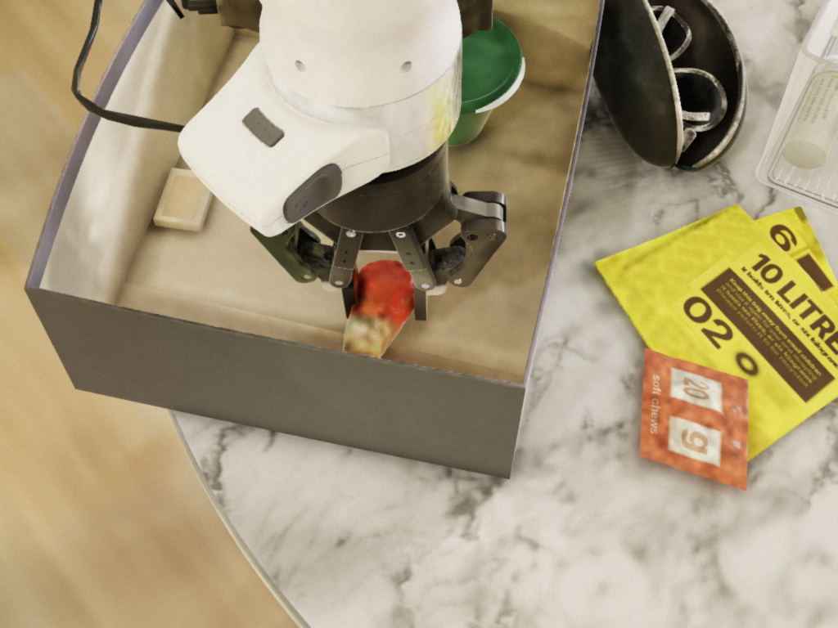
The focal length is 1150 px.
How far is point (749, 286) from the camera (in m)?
0.732
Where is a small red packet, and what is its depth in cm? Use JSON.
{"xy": [705, 411], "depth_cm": 68.0}
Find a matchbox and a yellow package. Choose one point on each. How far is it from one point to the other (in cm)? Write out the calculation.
Matchbox: pixel (189, 196), depth: about 76.1 cm
Yellow package: pixel (754, 270), depth: about 73.9 cm
Difference across the image: about 37.1 cm
Depth difference = 76.1 - 73.9 = 2.2 cm
Total distance = sqrt(difference across the image^2 + depth difference^2) = sqrt(37.1^2 + 2.2^2) = 37.2 cm
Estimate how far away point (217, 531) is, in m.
1.409
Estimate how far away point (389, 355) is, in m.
0.708
